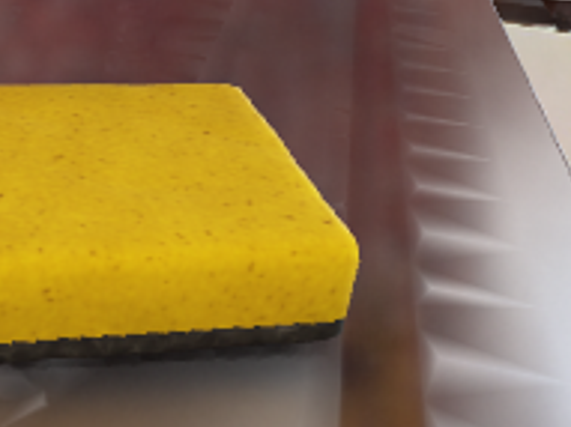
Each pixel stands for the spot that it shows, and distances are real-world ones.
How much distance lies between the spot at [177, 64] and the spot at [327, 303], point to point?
5.4 in
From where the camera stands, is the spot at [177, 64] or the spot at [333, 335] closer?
The spot at [333, 335]
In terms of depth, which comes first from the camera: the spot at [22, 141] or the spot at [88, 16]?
The spot at [22, 141]
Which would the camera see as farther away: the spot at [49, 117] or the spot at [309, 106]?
The spot at [309, 106]
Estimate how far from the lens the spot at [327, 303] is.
5.9 in
